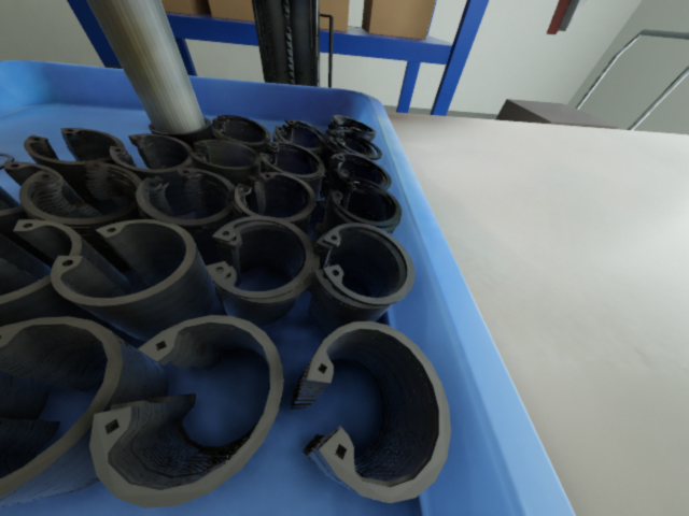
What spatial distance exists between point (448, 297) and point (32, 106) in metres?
0.42

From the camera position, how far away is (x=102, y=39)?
81.6 cm

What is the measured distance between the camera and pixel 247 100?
240mm

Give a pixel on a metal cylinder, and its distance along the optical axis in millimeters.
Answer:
(131, 33), 101 millimeters

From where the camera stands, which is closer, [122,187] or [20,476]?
[20,476]

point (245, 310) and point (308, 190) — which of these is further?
point (308, 190)

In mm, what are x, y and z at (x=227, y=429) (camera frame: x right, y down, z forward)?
(-38, 56, 71)

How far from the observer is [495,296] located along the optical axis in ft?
0.39

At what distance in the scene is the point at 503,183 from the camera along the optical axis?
0.20 meters

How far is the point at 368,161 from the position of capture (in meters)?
0.13

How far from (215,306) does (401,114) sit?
34.7cm

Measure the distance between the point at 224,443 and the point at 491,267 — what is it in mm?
151

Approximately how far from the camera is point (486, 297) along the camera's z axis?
116mm

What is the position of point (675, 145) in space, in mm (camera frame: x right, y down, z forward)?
(488, -166, 320)

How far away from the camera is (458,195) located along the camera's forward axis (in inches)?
7.17

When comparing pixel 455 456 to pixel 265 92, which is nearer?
pixel 455 456

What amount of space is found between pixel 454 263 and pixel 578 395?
0.07 metres

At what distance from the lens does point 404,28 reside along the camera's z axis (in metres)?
0.96
